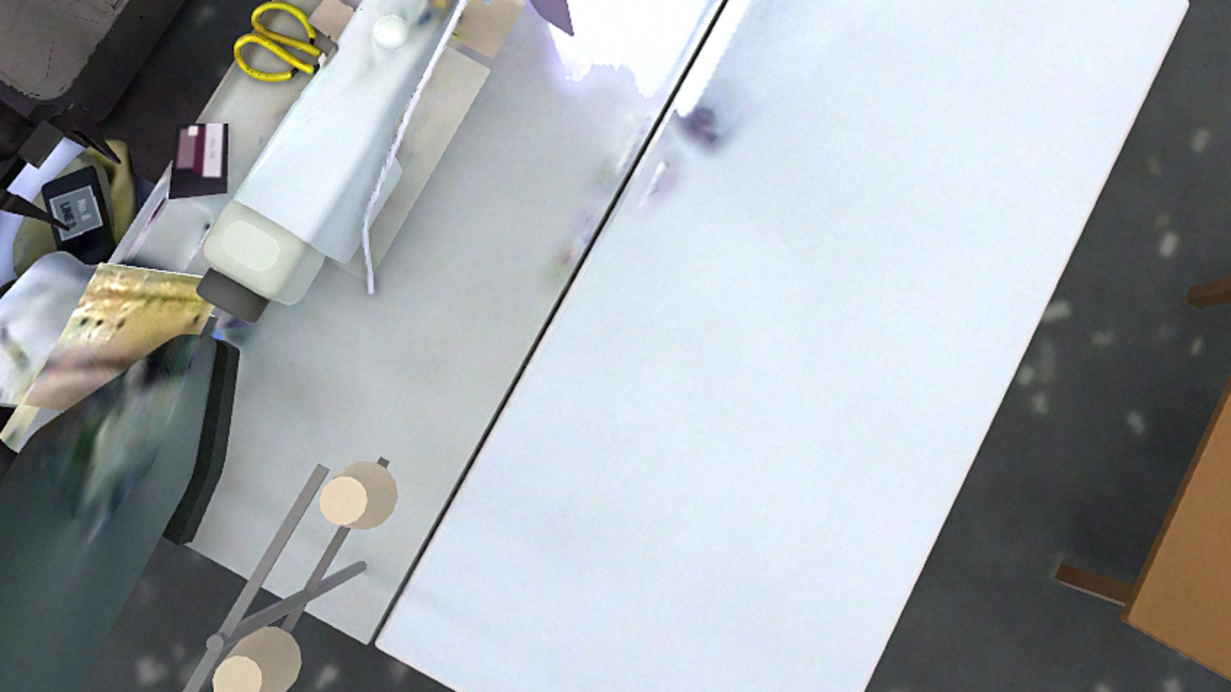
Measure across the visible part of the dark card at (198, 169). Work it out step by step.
Physical span ≈ 9.2 cm
Opposite edges: (198, 123), (198, 196)
Apparent span = 196 - 123 = 73 px
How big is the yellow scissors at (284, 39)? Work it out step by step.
Physical span ≈ 10.7 cm
Opposite edges: (235, 59), (315, 27)
Apparent span = √((315 - 235)² + (59 - 27)²) = 86 px
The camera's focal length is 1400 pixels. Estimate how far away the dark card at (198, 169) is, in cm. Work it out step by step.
Distance = focal length × physical span / apparent span = 1400 × 9.2 / 73 = 176.4 cm
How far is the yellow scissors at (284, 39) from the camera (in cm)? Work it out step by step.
Distance = focal length × physical span / apparent span = 1400 × 10.7 / 86 = 174.2 cm
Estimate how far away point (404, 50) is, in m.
1.576
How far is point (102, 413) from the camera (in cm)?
161.0
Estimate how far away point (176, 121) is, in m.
2.542
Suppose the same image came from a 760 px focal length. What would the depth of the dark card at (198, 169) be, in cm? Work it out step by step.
Distance = focal length × physical span / apparent span = 760 × 9.2 / 73 = 95.8 cm
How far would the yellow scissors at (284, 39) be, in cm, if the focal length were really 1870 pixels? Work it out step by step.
Distance = focal length × physical span / apparent span = 1870 × 10.7 / 86 = 232.7 cm
